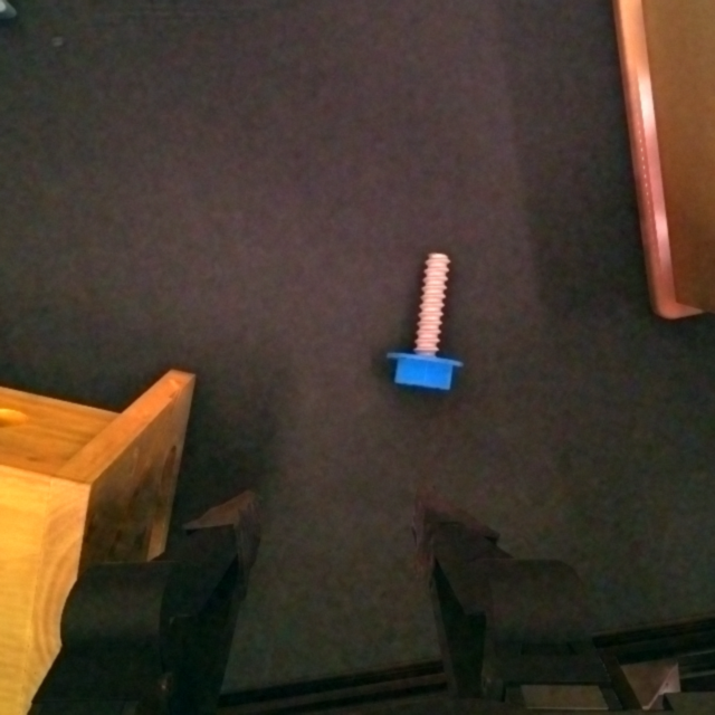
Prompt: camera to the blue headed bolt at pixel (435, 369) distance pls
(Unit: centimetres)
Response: It's roughly 28.2 cm from the lens.

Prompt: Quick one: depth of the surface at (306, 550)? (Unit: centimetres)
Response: About 33.4 cm from the camera.

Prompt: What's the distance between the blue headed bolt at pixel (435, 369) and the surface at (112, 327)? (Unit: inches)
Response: About 6.1 in, straight-line.

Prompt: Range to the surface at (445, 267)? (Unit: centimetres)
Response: Approximately 29.1 cm.

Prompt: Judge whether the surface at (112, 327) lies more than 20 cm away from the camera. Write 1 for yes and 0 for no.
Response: 1

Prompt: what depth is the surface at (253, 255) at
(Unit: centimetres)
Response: 30.2 cm, roughly.

